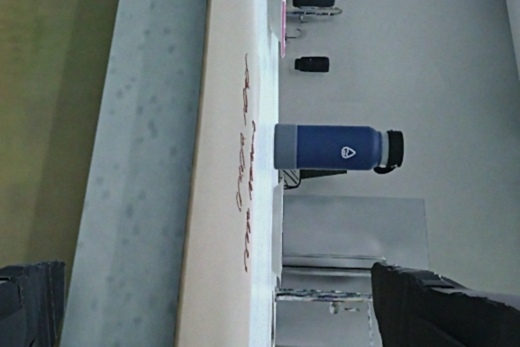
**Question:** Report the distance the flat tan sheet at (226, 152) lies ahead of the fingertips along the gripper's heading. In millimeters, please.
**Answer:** 60mm

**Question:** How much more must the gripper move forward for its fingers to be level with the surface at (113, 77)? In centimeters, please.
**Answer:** 6cm

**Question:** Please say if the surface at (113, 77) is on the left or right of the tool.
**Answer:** Left

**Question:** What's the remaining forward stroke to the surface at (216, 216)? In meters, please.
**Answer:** 0.04m

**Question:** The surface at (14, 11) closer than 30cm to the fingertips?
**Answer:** Yes

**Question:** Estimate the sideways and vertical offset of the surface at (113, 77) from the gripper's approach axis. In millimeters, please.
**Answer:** Left 33mm, up 48mm

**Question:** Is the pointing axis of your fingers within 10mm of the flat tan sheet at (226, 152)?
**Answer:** No

